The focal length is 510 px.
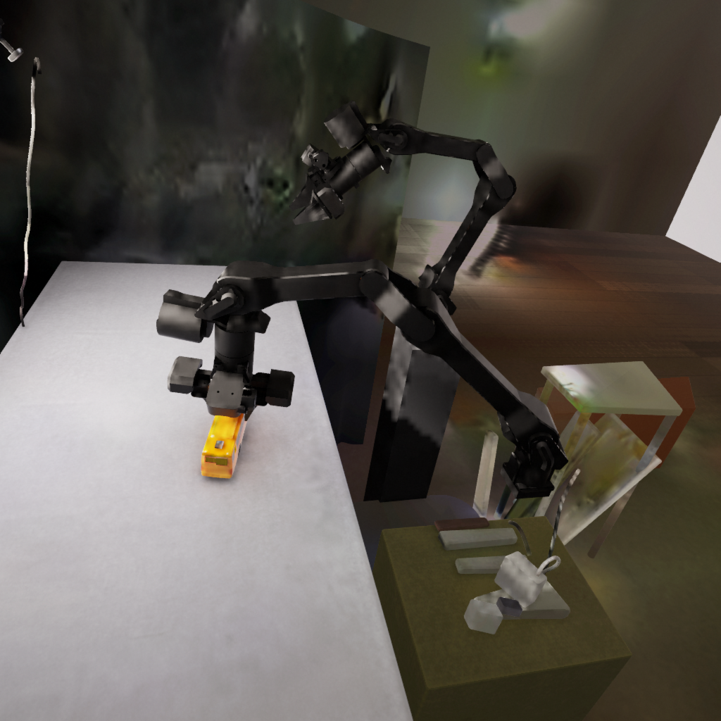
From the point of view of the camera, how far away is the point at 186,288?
4.249ft

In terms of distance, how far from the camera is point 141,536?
66.6 cm

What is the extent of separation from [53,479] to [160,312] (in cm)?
29.3

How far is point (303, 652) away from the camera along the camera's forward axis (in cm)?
56.7

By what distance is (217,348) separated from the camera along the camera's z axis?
0.721m

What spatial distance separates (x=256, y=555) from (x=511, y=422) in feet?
1.330

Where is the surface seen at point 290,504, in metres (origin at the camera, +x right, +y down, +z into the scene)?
(-0.103, 0.212, 0.743)

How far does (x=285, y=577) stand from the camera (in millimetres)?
642

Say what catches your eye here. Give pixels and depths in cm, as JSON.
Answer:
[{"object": "orange toy bus", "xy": [225, 453], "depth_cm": 73.9}]

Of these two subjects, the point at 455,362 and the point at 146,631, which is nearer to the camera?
the point at 146,631

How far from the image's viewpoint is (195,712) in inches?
19.89

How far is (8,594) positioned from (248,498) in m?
0.296

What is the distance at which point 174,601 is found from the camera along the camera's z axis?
0.598 meters

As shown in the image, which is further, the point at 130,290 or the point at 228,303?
the point at 130,290

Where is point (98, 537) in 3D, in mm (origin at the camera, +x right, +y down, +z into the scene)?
(-341, 230, 657)

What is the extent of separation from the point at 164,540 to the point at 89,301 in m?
0.735

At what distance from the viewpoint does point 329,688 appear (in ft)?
1.768

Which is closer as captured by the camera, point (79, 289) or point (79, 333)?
point (79, 333)
